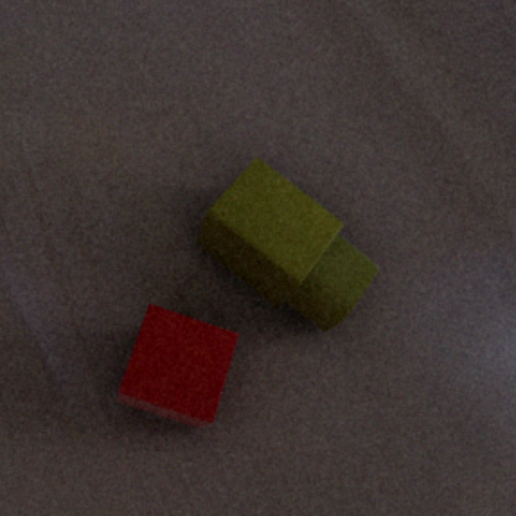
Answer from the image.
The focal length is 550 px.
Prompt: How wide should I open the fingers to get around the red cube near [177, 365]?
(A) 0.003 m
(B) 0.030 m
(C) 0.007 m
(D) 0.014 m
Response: (B)

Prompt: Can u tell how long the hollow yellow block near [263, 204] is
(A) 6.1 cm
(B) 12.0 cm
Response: (A)

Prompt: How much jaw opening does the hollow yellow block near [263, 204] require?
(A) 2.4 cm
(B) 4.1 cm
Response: (B)

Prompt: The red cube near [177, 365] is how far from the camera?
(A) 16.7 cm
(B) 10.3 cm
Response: (A)

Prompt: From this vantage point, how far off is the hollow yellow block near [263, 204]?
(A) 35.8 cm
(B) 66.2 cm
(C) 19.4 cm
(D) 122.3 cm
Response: (C)

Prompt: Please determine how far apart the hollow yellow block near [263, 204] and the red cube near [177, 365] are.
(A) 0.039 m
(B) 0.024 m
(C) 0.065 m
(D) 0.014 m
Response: (C)

